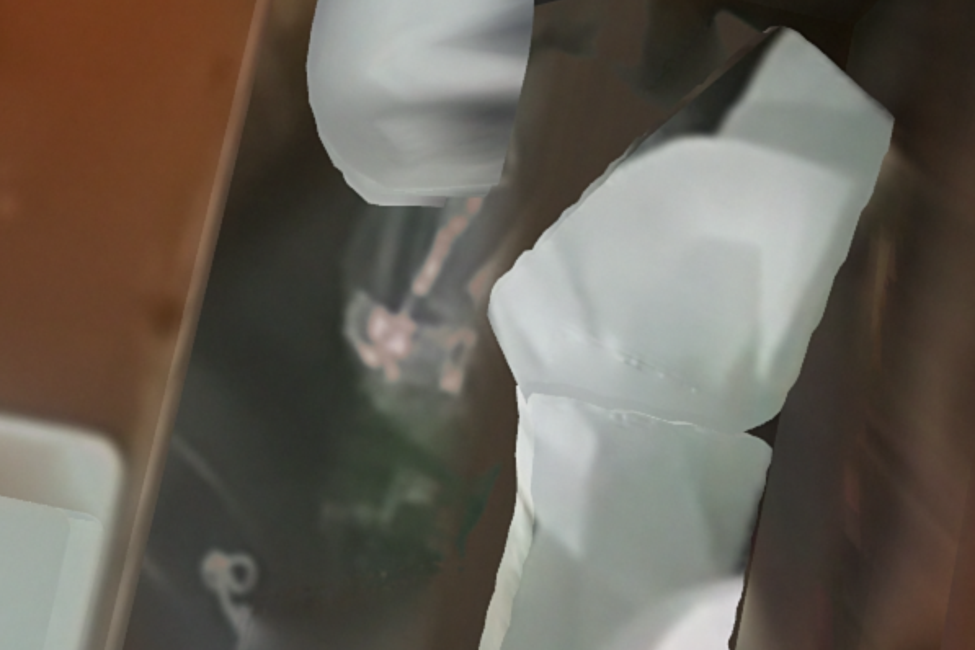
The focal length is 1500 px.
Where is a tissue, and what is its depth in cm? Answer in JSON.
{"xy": [696, 227], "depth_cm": 30.5}
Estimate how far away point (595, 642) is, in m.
0.288
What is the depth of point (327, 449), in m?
0.339
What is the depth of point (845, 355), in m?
0.305
